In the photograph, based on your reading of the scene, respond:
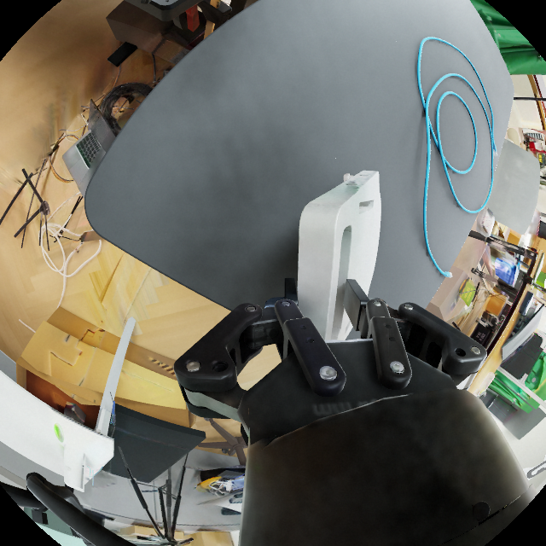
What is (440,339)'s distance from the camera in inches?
3.67

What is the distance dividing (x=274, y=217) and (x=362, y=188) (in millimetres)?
160

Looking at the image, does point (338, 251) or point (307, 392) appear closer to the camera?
point (307, 392)

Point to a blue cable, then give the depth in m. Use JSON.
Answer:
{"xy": [493, 148], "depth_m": 0.415}

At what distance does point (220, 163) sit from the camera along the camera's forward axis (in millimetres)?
265

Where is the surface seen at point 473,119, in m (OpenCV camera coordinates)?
(0.520, -0.396, 0.365)

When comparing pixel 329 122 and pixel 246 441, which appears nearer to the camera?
pixel 246 441

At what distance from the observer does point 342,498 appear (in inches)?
0.93

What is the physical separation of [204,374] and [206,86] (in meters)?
0.31

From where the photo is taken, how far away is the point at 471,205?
453 millimetres

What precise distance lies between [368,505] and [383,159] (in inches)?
16.32

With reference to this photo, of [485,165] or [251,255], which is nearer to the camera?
[251,255]

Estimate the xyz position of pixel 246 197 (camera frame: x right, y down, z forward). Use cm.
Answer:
(-3.4, -9.6, 29.1)

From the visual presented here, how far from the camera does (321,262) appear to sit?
12.5 centimetres

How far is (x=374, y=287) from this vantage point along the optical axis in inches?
16.53

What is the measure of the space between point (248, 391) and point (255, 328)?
4.6 centimetres

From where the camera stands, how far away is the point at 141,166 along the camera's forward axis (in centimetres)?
23.5

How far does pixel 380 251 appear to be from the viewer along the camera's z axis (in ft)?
1.29
